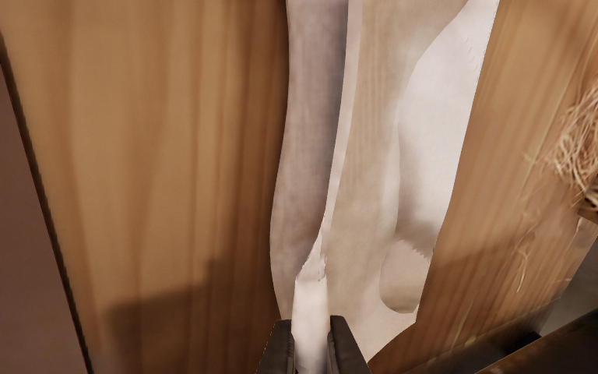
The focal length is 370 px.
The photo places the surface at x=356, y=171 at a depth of 4 in.
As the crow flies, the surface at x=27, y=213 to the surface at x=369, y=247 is 3 in.
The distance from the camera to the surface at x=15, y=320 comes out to 3 in.
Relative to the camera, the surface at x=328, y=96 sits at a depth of 3 in.
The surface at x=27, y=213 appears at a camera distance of 3 in.
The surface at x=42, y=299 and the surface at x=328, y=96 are 3 in apart.
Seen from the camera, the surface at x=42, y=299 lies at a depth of 3 in.
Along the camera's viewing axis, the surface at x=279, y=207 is 4 in out.
